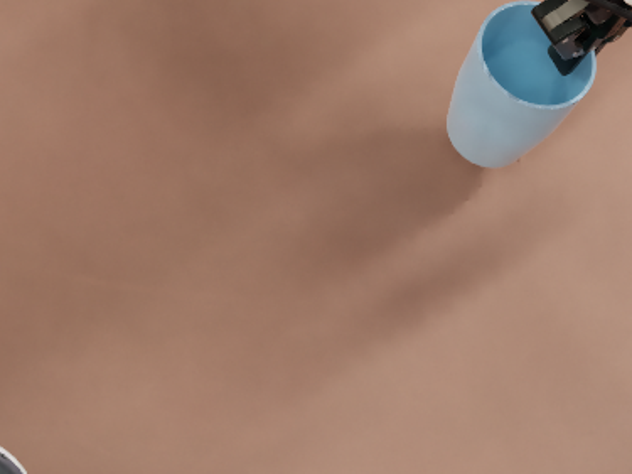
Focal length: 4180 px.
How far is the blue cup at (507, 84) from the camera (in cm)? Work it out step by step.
Real size ~ 7.6 cm
Endpoints: (468, 50), (557, 128)
Apparent size = sqrt((557 - 468)**2 + (128 - 50)**2) = 118 px
Depth = focal length * real size / apparent size = 4180 * 7.6 / 118 = 269.2 cm
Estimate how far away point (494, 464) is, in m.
2.64
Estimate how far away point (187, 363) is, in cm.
260.3
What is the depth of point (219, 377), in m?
2.61
